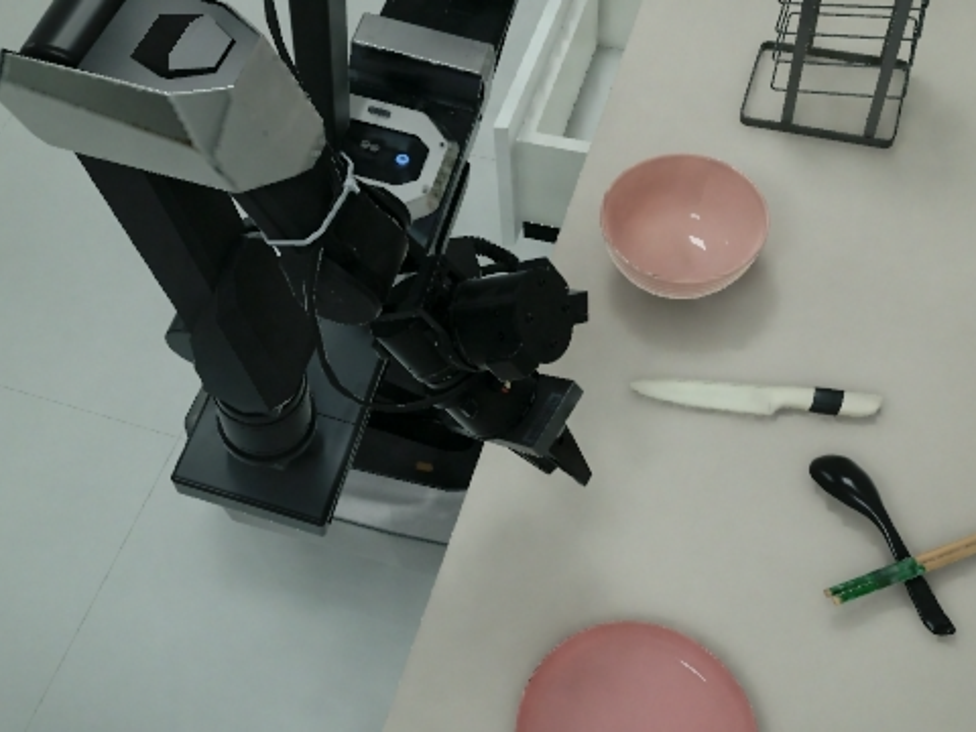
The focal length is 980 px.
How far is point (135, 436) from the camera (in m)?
1.83
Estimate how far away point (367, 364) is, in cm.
95.8
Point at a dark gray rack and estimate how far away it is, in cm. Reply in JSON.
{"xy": [889, 47], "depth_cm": 87.2}
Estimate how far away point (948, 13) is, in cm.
105.2
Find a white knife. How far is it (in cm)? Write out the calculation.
Location: (682, 391)
Edge pixels: (634, 392), (879, 406)
Size in pixels = √((879 − 634)² + (406 − 392)²) = 245 px
True size ≈ 20.0 cm
Distance from the camera = focal length × true size / size in pixels = 980 × 20.0 / 245 = 80.0 cm
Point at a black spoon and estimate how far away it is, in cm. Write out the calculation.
Location: (865, 493)
Edge pixels: (819, 455), (900, 536)
Size in pixels = √((900 − 819)² + (536 − 455)²) = 115 px
True size ≈ 8.7 cm
Distance from the camera = focal length × true size / size in pixels = 980 × 8.7 / 115 = 74.1 cm
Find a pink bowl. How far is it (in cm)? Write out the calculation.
Location: (657, 214)
Edge pixels: (612, 259), (757, 187)
Size in pixels = √((757 − 612)² + (259 − 187)²) = 162 px
True size ≈ 15.0 cm
Distance from the camera = focal length × true size / size in pixels = 980 × 15.0 / 162 = 90.7 cm
